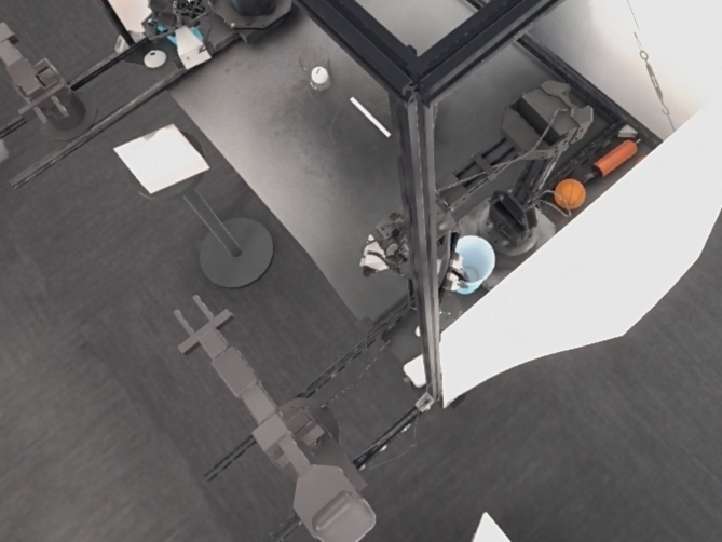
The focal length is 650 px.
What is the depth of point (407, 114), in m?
0.402
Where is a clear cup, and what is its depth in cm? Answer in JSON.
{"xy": [310, 59], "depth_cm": 159.3}
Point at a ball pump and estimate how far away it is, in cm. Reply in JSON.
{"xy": [614, 154], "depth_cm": 145.0}
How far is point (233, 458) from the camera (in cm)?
126.4
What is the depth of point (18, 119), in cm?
163.2
